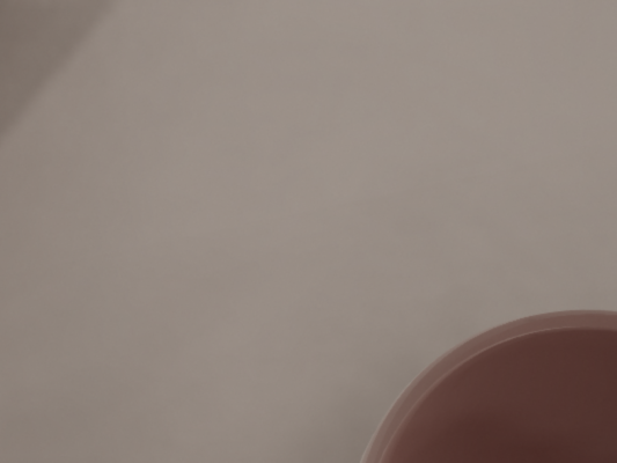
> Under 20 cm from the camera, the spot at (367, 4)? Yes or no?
no
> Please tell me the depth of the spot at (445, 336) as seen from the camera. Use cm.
22.5
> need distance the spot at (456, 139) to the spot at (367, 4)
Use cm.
7.2
